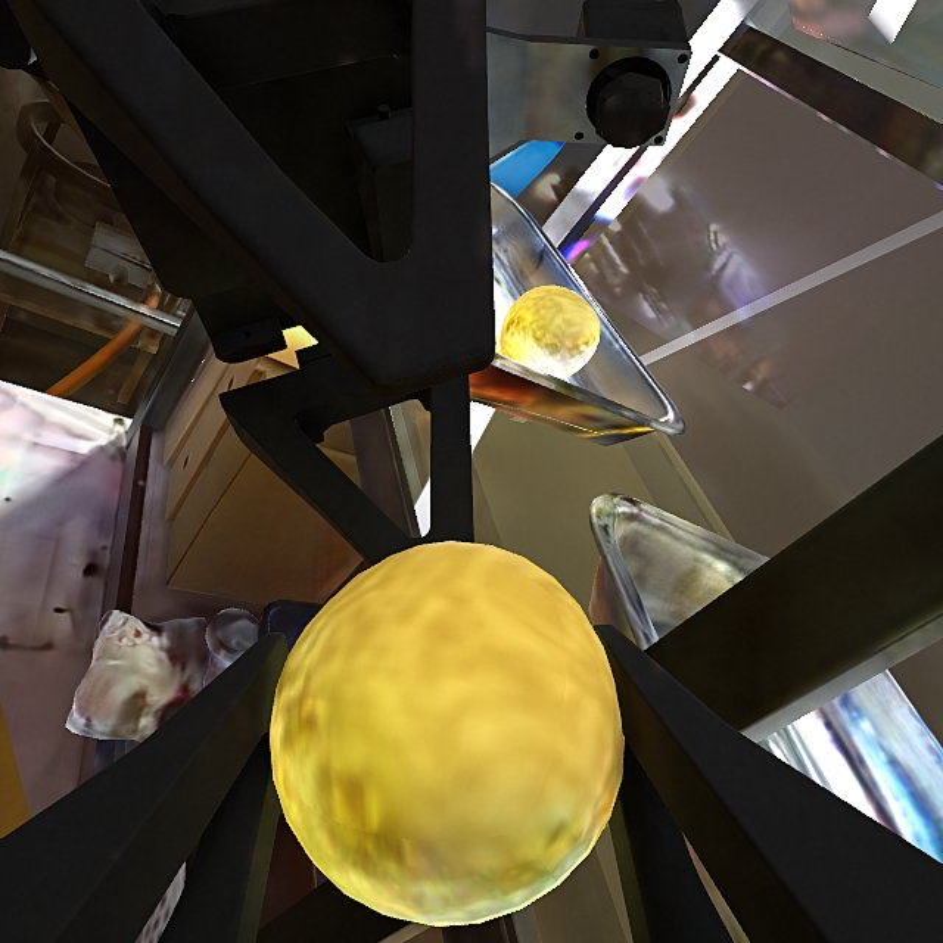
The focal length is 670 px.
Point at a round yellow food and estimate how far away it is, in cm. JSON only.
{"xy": [402, 690], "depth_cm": 7.7}
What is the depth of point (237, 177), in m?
0.080
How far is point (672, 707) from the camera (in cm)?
7.9
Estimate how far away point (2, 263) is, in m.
0.970
